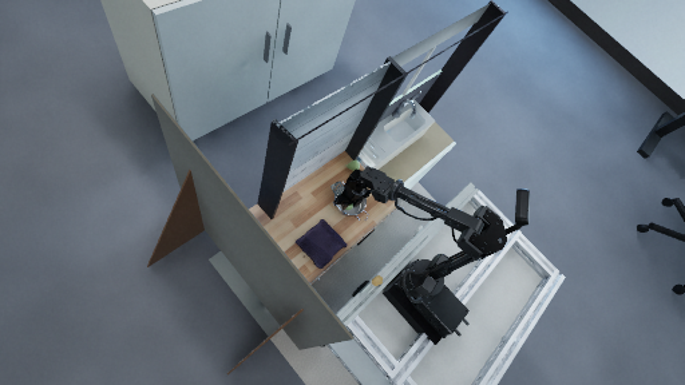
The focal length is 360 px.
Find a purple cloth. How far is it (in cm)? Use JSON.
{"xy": [324, 238], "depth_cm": 100.1}
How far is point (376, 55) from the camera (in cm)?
212.8
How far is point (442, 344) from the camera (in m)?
1.028
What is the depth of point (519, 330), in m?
1.066
